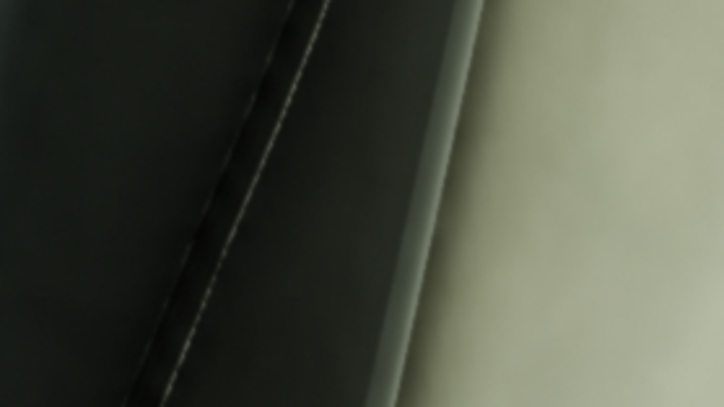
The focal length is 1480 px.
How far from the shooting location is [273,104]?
0.492ft

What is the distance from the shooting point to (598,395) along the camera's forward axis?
151mm

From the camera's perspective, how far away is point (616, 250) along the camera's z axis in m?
0.155

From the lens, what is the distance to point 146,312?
15.0 cm

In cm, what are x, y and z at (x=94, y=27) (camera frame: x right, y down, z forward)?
(-2.8, -1.9, 15.9)

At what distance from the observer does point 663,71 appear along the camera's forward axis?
0.525ft

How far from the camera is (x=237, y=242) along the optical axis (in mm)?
151

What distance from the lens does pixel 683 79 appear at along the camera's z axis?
15.9 cm

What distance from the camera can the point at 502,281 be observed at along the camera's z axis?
15.7 centimetres

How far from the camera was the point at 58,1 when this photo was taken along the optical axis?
0.161 m

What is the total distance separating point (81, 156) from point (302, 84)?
0.95 inches

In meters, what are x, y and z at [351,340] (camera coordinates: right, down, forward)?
(-0.001, 0.014, 0.148)

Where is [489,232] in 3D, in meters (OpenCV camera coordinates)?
(0.014, 0.003, 0.159)

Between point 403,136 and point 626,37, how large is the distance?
0.094ft
